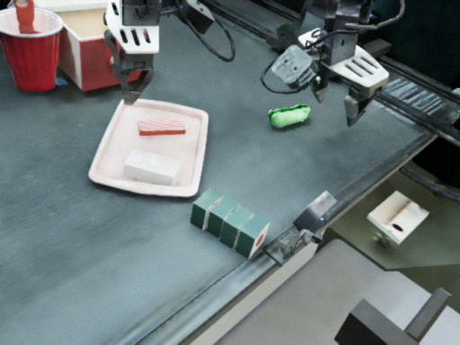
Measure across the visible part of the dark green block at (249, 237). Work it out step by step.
Real size ≈ 5.2 cm
Endpoints: (240, 254), (262, 217)
Size in pixels = √((262 - 240)² + (254 - 217)²) = 43 px
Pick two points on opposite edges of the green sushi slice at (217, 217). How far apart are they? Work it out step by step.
Real size ≈ 5.1 cm
Endpoints: (209, 232), (230, 197)
Size in pixels = √((230 - 209)² + (232 - 197)²) = 41 px
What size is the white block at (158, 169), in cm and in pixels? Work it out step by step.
Real size ≈ 7.4 cm
Endpoints: (125, 160), (178, 175)
Size in pixels = √((178 - 125)² + (175 - 160)²) = 55 px
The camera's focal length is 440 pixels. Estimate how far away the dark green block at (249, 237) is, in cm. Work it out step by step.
Distance = focal length · real size / size in pixels = 440 · 5.2 / 43 = 53.2 cm
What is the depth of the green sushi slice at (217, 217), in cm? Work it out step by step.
Distance = focal length · real size / size in pixels = 440 · 5.1 / 41 = 54.7 cm
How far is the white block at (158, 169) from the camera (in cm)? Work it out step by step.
Distance = focal length · real size / size in pixels = 440 · 7.4 / 55 = 59.2 cm
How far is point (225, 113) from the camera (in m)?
0.779
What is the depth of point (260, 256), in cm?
54.6
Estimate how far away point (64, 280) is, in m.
0.472
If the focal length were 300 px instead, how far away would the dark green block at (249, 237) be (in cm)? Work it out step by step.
Distance = focal length · real size / size in pixels = 300 · 5.2 / 43 = 36.3 cm
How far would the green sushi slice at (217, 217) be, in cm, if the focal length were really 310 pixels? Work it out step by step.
Distance = focal length · real size / size in pixels = 310 · 5.1 / 41 = 38.6 cm
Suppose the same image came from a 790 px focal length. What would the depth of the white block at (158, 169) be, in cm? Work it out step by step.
Distance = focal length · real size / size in pixels = 790 · 7.4 / 55 = 106.3 cm
